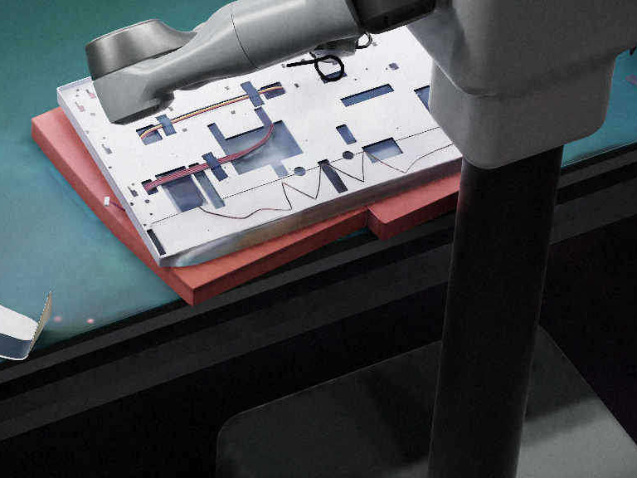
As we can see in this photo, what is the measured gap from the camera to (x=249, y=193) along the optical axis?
14.060ft

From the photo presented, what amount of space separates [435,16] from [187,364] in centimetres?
116.0

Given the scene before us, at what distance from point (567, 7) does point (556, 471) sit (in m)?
1.04

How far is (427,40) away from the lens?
3943 mm

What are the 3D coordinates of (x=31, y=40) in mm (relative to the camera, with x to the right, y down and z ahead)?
(-414, -286, 4576)

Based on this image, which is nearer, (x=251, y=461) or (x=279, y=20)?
(x=279, y=20)

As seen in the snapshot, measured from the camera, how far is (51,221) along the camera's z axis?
4.32 meters

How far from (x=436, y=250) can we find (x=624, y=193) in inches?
13.57

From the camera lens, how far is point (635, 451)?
4.74 m

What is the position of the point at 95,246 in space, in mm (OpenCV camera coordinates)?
(-301, 10, 4286)

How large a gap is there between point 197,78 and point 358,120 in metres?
0.54

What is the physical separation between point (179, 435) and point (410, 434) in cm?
48.8

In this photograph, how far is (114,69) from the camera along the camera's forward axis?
3.90 meters

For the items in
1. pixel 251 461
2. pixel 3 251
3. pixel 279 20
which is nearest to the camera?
pixel 279 20

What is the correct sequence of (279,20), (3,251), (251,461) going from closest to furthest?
(279,20), (3,251), (251,461)

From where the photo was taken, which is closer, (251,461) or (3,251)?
(3,251)

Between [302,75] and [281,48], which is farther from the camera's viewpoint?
[302,75]

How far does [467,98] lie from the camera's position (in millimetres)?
3999

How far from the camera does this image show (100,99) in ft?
12.89

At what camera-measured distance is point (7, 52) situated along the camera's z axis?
4.55 metres

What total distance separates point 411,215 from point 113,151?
1.363 ft

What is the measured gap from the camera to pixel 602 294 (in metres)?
5.34

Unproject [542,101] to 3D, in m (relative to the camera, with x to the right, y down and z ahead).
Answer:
(0.283, -0.174, 4.013)
